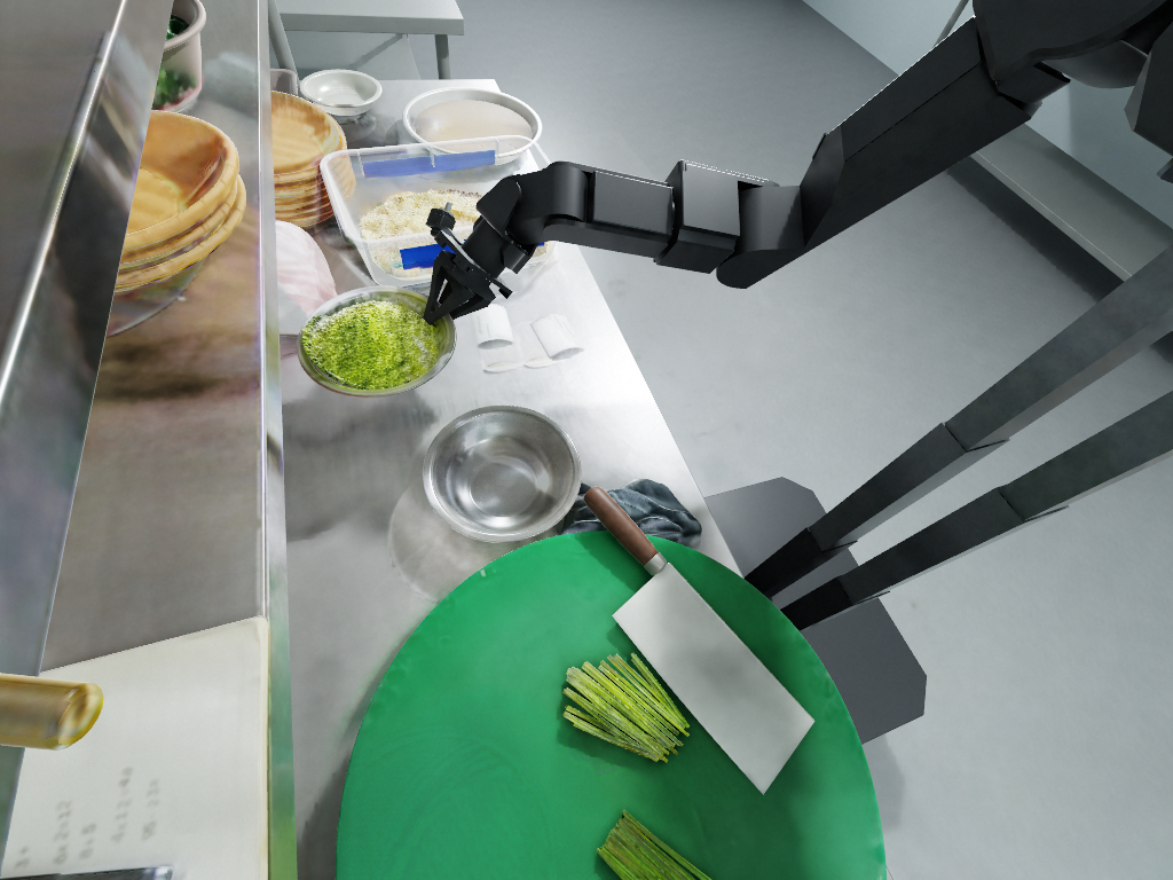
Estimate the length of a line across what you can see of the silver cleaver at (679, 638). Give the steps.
Physical size: about 8.7 cm
Opposite edges: (651, 664), (712, 609)
Apparent size = sqrt((712 - 651)^2 + (664 - 609)^2) = 82 px
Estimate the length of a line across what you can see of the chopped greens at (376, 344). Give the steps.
Physical size: about 15.2 cm
Opposite edges: (312, 363), (432, 328)
Apparent size = sqrt((432 - 312)^2 + (363 - 328)^2) = 125 px
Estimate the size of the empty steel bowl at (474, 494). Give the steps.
Physical size: about 18.9 cm
Opposite edges: (422, 473), (581, 473)
Apparent size = 581 - 422 = 159 px
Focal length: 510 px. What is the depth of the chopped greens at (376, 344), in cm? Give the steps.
Depth = focal length * physical size / apparent size = 510 * 15.2 / 125 = 62.0 cm
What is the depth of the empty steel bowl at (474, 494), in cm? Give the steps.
Depth = focal length * physical size / apparent size = 510 * 18.9 / 159 = 60.6 cm
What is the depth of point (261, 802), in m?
0.278
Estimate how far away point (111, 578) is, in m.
0.338
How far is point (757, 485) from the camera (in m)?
1.356
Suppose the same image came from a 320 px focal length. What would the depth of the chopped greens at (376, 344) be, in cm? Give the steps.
Depth = focal length * physical size / apparent size = 320 * 15.2 / 125 = 38.9 cm
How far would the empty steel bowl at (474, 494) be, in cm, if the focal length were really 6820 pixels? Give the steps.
Depth = focal length * physical size / apparent size = 6820 * 18.9 / 159 = 810.7 cm
